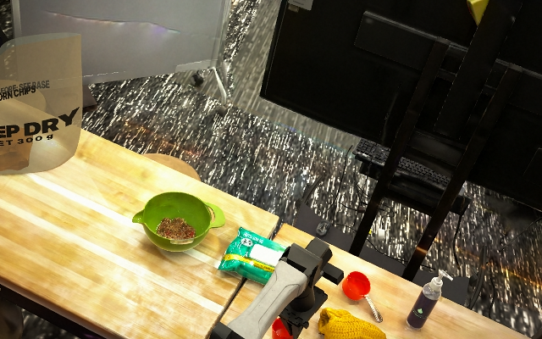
how wide the green bowl is? A rough figure will do.
Answer:
It's about 0.2 meters across.
How far do you reckon the green bowl at (201, 212) is from the purple pump bottle at (423, 310)? A rough figure will do.
Answer:
Straight line: 0.7 meters.
From this vantage point, how far off is the green bowl? A rough figure will do.
Answer:
The depth is 1.8 meters.
